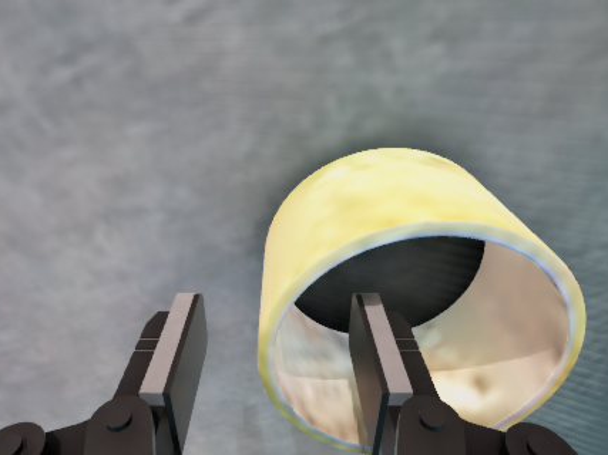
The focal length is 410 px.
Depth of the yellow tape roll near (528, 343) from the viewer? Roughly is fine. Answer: 0.13 metres
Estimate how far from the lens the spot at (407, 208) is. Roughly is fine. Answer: 0.10 metres
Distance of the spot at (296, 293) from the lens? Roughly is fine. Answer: 0.10 metres
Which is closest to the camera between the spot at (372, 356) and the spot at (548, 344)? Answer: The spot at (372, 356)
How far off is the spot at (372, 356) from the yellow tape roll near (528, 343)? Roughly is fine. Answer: 0.06 metres
